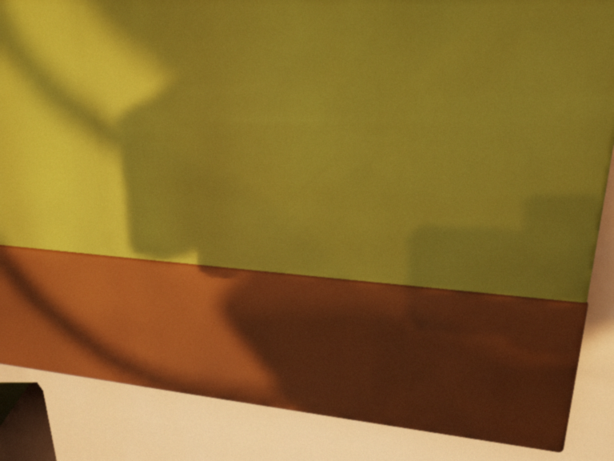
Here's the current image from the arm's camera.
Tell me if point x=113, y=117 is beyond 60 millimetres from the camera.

Yes

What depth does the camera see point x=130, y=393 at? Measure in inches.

Roughly 8.4 inches.

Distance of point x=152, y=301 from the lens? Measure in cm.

Roughly 14.9 centimetres.

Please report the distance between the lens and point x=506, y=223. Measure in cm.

It's 12.0 centimetres away.

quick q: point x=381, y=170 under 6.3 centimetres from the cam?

No

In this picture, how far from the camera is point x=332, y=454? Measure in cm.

I'd estimate 19.8 centimetres.

